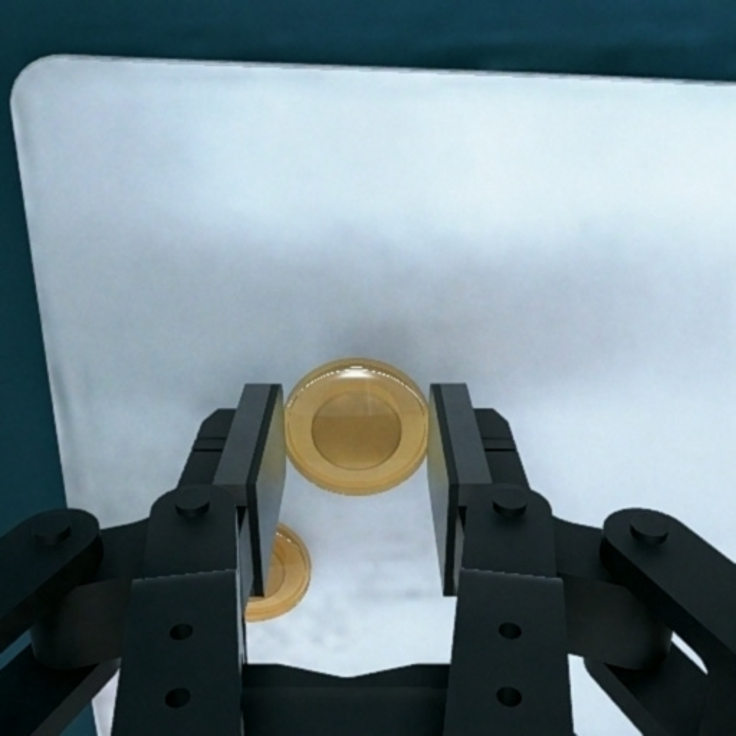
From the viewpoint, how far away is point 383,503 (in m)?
0.19

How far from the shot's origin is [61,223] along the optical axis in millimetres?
160

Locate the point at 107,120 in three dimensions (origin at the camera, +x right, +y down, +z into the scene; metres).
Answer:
(-0.048, -0.046, 0.152)

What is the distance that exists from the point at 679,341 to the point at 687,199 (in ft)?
0.10

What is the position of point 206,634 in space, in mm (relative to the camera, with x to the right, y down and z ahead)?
(-17, 29, 87)

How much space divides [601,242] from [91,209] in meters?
0.10

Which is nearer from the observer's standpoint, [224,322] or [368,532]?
[224,322]

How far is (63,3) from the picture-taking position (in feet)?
0.48

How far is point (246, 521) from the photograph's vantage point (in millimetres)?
125

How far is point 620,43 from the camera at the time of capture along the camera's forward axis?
0.15 m

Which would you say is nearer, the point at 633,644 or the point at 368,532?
the point at 633,644

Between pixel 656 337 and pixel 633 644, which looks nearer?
pixel 633 644

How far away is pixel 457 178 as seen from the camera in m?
0.16

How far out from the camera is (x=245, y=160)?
0.509ft

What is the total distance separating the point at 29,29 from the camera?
148 millimetres

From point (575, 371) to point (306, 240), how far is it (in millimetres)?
64
